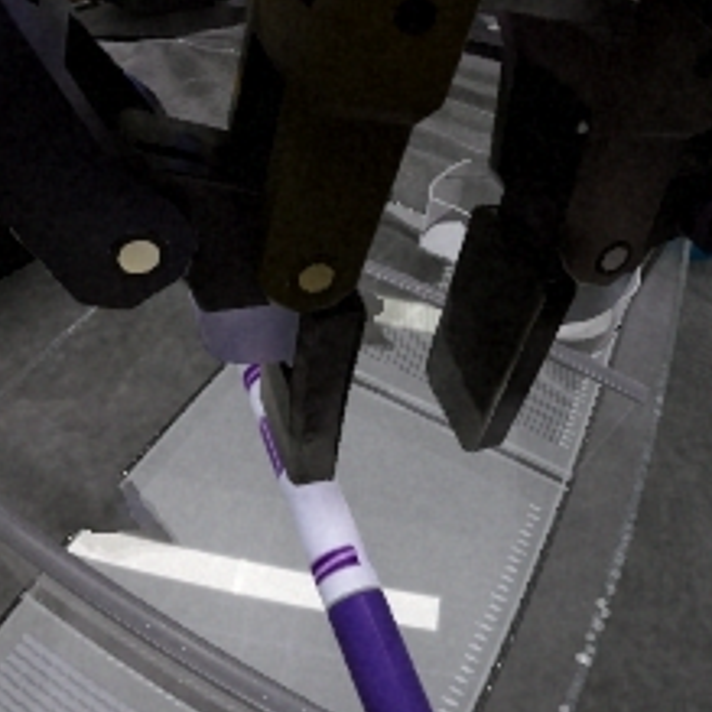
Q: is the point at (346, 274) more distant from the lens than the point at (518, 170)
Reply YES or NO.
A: NO
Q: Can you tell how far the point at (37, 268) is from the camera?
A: 23.9 centimeters
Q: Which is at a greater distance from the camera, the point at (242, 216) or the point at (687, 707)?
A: the point at (687, 707)
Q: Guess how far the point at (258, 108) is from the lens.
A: 7.6 centimeters
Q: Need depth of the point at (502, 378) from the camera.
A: 9.9 centimeters
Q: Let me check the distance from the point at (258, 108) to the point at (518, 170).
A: 3.8 centimeters
